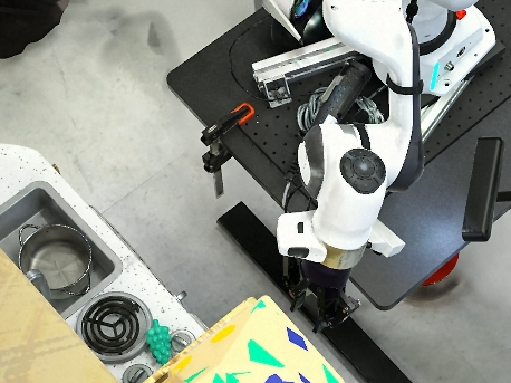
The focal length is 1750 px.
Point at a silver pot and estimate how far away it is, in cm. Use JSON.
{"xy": [57, 264], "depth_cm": 318.5}
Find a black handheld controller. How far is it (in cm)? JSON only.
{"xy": [341, 99], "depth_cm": 304.4}
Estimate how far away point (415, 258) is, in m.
2.979
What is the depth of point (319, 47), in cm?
310.5
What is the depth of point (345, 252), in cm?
251.1
